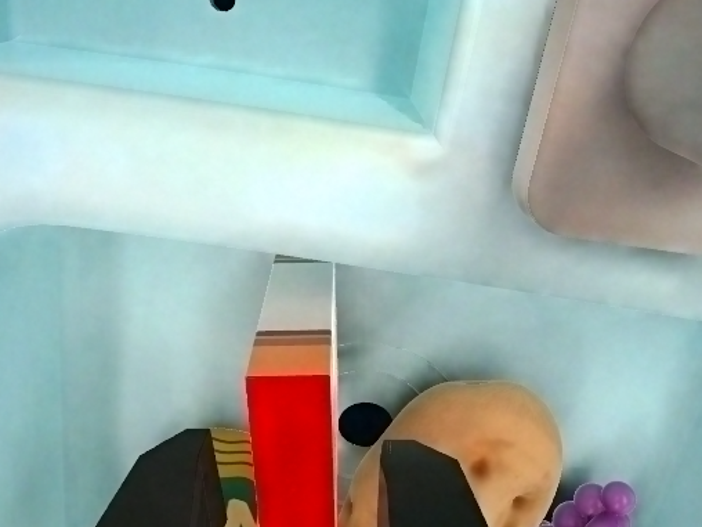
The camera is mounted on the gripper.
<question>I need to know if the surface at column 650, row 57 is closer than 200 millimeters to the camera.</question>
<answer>Yep.</answer>
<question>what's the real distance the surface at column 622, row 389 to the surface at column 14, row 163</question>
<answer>About 181 millimeters.</answer>
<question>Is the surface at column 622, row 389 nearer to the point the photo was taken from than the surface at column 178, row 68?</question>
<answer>Nope.</answer>
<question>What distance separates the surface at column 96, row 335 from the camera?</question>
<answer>About 195 millimeters.</answer>
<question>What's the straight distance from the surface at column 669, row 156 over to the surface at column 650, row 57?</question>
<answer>About 21 millimeters.</answer>
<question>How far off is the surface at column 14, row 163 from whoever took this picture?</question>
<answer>About 116 millimeters.</answer>
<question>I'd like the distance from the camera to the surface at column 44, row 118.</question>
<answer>About 113 millimeters.</answer>
